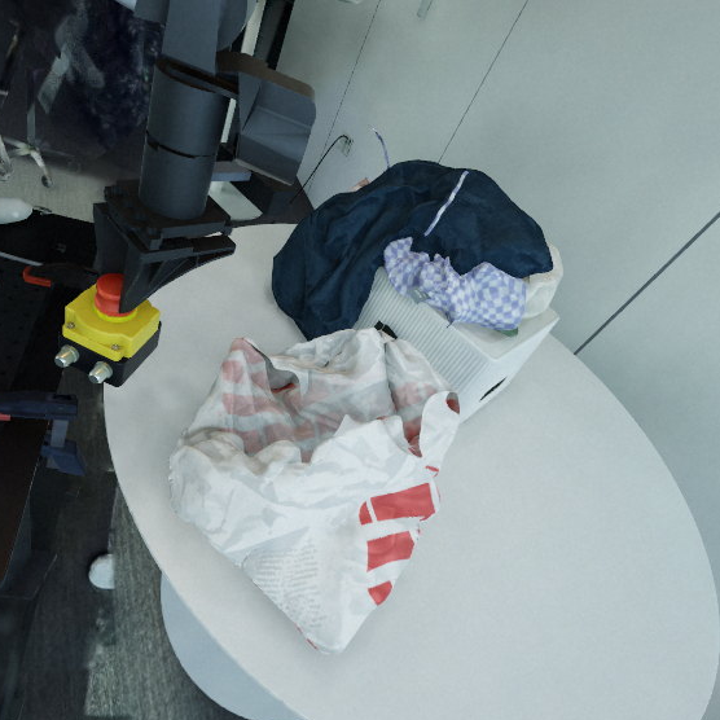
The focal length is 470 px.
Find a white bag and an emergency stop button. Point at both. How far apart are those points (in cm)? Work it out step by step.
White bag: pixel (304, 421), depth ~ 59.7 cm
Emergency stop button: pixel (132, 337), depth ~ 44.0 cm
Gap across the image ~ 19.2 cm
Depth gap = 59.7 - 44.0 = 15.7 cm
Distance = sqrt(gap across the image**2 + depth gap**2) = sqrt(19.2**2 + 15.7**2) = 24.8 cm
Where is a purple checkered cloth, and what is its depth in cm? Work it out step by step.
Position in the image: (422, 277)
Edge pixels: (385, 268), (522, 314)
Apparent size = sqrt((522 - 385)**2 + (314 - 268)**2) = 145 px
True size ~ 19.4 cm
Distance = focal length * true size / apparent size = 470 * 19.4 / 145 = 62.9 cm
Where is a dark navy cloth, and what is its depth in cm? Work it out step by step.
Position in the image: (338, 242)
Edge pixels: (272, 275), (516, 204)
Apparent size = sqrt((516 - 272)**2 + (275 - 204)**2) = 254 px
True size ~ 37.9 cm
Distance = focal length * true size / apparent size = 470 * 37.9 / 254 = 70.1 cm
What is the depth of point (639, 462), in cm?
85.2
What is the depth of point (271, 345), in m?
0.741
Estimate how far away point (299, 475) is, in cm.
40.6
